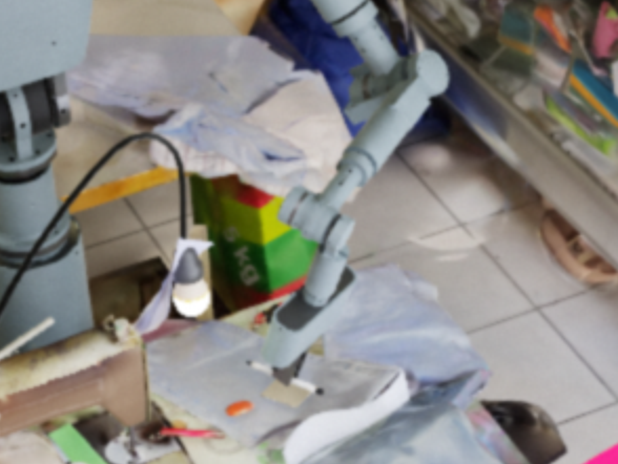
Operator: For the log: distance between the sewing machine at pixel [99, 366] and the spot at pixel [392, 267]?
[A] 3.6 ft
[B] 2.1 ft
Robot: B
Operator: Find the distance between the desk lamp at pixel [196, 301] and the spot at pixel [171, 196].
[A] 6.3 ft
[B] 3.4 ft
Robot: A
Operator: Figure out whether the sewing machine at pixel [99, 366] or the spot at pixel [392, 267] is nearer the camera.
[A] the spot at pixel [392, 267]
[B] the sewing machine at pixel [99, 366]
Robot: B
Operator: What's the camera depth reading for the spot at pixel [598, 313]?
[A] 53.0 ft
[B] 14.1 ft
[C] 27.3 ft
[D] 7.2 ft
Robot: B
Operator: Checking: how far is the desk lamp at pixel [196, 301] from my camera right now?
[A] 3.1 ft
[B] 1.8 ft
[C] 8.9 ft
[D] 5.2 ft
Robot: C
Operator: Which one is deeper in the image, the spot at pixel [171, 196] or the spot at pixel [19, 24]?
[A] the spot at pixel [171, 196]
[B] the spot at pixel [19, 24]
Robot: A
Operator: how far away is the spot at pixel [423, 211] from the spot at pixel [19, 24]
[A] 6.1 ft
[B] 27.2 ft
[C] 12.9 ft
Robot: A
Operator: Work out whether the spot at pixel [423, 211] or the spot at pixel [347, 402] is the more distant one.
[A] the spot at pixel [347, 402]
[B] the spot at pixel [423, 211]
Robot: B
